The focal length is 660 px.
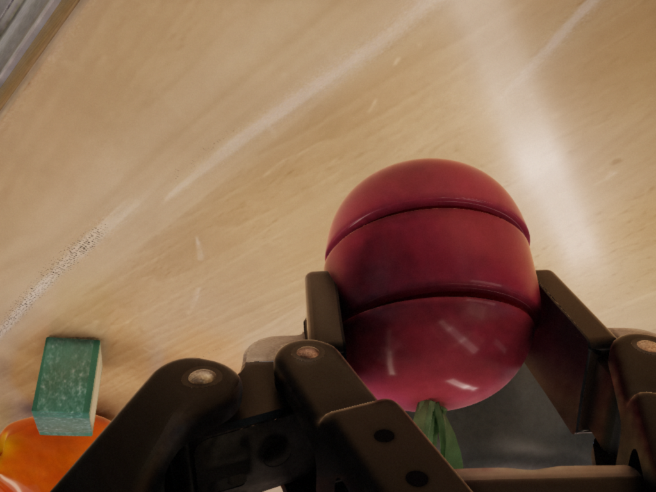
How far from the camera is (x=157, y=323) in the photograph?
13.08 inches

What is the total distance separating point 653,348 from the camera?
11.6 centimetres

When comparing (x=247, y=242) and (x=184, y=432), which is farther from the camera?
(x=247, y=242)

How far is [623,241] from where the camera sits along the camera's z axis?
0.949 feet

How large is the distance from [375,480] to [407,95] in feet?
0.503

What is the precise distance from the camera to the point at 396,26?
0.619 feet

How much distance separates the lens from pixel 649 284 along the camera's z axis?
0.322 metres

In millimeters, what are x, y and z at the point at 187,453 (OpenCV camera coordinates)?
(-23, 34, 107)

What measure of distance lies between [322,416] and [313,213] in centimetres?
16.8

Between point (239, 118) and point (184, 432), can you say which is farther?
point (239, 118)

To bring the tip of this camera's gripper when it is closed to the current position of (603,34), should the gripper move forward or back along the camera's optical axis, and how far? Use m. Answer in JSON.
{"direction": "forward", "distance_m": 0.029}

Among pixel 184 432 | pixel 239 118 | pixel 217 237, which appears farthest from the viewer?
pixel 217 237

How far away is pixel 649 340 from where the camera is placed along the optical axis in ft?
0.392

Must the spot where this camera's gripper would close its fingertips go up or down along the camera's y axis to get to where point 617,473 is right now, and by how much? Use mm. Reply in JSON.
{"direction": "down", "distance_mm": 17}

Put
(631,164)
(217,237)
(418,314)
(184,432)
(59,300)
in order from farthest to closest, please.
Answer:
(59,300) → (217,237) → (631,164) → (418,314) → (184,432)

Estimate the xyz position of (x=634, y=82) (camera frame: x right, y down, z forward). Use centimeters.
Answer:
(9.8, -5.2, 21.1)

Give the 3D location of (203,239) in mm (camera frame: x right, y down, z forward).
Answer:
(-51, -3, 273)

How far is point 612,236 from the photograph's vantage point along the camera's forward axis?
285mm

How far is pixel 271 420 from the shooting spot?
110mm

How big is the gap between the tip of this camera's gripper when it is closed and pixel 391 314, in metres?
0.034

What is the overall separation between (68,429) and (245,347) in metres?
0.098

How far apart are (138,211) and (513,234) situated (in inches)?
6.21

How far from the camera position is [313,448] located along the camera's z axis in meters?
0.098

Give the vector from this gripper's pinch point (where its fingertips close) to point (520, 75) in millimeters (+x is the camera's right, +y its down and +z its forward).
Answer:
(36, -68, 40)

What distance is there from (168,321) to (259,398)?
0.229 metres

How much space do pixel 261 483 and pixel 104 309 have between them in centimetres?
22.6

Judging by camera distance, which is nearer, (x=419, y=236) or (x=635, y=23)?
(x=419, y=236)
